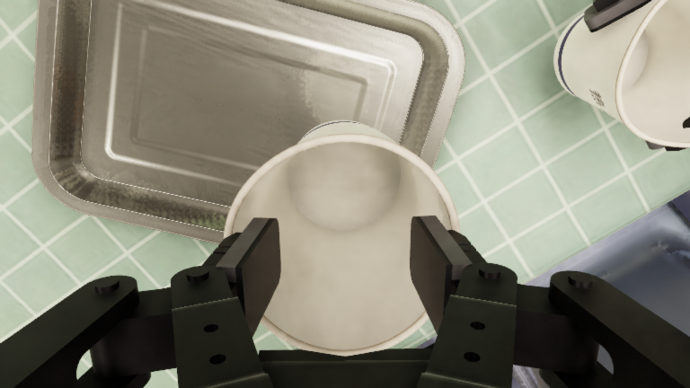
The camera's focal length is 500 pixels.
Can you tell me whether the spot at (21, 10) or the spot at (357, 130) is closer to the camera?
the spot at (357, 130)

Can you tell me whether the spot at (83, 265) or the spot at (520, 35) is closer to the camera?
the spot at (520, 35)

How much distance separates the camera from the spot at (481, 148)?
around 34.7 centimeters

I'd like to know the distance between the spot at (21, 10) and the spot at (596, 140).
around 38.6 centimeters

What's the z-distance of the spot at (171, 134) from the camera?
around 33.8 centimeters

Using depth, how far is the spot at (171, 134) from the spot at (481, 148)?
around 21.3 centimeters

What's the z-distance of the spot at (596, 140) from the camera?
around 34.6 centimeters

